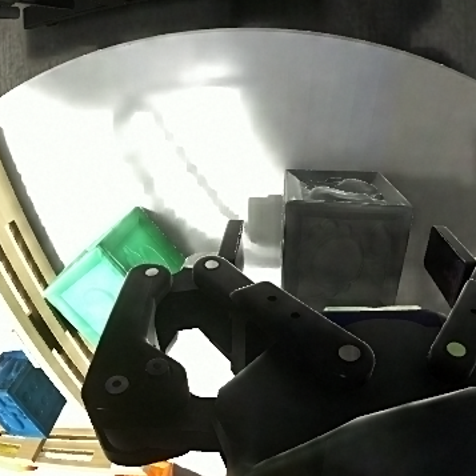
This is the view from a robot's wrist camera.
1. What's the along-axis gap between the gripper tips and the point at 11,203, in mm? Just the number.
24
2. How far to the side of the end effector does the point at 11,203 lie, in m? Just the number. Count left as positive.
+0.197
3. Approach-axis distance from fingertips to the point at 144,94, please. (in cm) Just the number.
3.3
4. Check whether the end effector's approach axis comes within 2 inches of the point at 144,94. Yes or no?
no
